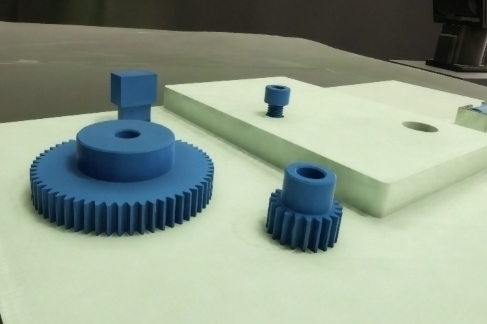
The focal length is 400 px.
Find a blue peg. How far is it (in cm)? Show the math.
Position in the image: (130, 98)
Endpoints: (110, 96), (156, 96)
Size in pixels = 156 − 110 = 46 px
True size ≈ 2.3 cm
Distance = focal length × true size / size in pixels = 400 × 2.3 / 46 = 20.0 cm
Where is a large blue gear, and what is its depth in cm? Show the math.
Position in the image: (133, 179)
Endpoints: (30, 178), (213, 178)
Size in pixels = 213 − 30 = 183 px
True size ≈ 5.8 cm
Distance = focal length × true size / size in pixels = 400 × 5.8 / 183 = 12.7 cm
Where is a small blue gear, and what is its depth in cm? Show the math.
Position in the image: (312, 211)
Endpoints: (298, 246), (314, 164)
Size in pixels = √((314 − 298)² + (246 − 164)²) = 84 px
True size ≈ 2.5 cm
Distance = focal length × true size / size in pixels = 400 × 2.5 / 84 = 11.9 cm
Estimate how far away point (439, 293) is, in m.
0.103
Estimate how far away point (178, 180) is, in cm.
13.1
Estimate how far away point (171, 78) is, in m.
0.366
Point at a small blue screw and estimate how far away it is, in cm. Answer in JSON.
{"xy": [280, 93], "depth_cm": 19.2}
